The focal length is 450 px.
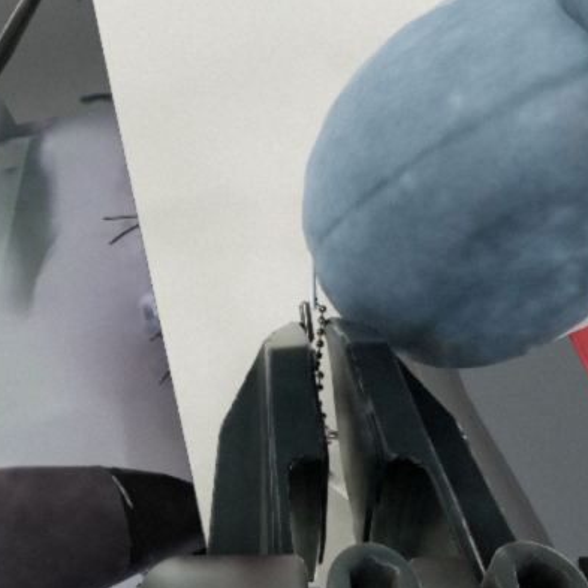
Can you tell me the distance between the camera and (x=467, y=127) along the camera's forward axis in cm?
6.8

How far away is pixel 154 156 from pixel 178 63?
0.082 m

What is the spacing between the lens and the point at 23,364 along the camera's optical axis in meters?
0.962

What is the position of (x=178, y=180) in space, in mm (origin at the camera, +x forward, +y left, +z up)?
(211, 55, 51)

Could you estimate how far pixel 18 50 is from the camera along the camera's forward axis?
1.325 m

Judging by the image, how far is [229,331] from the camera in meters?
0.163

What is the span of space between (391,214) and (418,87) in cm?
1.9

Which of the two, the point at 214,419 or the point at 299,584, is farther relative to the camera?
the point at 214,419

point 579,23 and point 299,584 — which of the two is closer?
point 299,584

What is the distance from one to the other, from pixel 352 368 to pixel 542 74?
0.156 feet

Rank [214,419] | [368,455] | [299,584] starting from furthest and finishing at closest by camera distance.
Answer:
[214,419] > [368,455] > [299,584]

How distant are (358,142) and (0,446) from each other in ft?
3.406

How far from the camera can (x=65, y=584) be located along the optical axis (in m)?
0.245

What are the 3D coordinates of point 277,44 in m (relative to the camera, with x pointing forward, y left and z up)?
(0.284, 0.012, 0.147)

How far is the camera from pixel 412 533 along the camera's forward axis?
0.194 feet

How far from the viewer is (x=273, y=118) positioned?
0.240 m

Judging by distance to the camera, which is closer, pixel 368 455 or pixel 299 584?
pixel 299 584

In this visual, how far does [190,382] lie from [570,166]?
0.123 metres

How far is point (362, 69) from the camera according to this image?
8.9 cm

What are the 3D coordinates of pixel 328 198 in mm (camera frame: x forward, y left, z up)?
(89, -6, 18)

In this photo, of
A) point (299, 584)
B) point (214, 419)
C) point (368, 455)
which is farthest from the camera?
point (214, 419)

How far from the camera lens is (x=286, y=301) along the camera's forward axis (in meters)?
0.172

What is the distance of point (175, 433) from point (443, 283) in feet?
2.953
